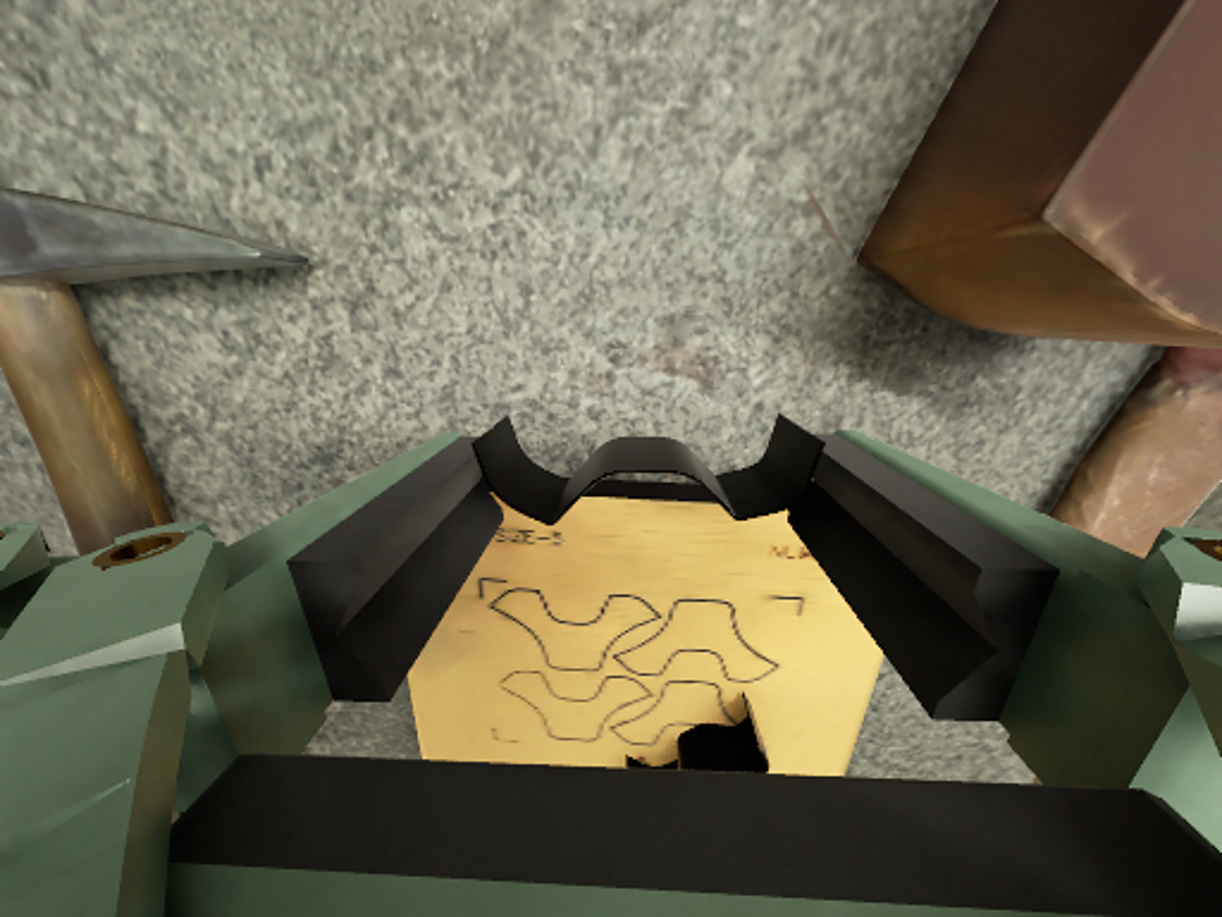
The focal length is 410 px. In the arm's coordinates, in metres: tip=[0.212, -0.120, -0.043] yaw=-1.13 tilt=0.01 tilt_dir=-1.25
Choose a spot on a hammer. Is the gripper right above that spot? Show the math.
Hammer: pixel (118, 478)
Going straight down, the gripper lands at: (637, 412)
Offset right in the picture ≈ -0.196 m
Offset up in the picture ≈ -0.019 m
Picture right, in the arm's axes = (cos(yaw), sin(yaw)) = (cos(-1.13), sin(-1.13)) = (0.427, -0.904)
Picture up, in the arm's axes = (-sin(yaw), cos(yaw)) = (0.904, 0.427)
Move = offset right * picture right + offset up * picture up = -0.196 * (0.427, -0.904) + (-0.019) * (0.904, 0.427) = (-0.101, 0.169) m
Target = tip + move = (0.212, -0.120) + (-0.101, 0.169) = (0.111, 0.049) m
Distance to move = sqrt((-0.101)^2 + 0.169^2) = 0.197 m
Lined up (within 0.02 m)? 0.197 >= 0.02, so no
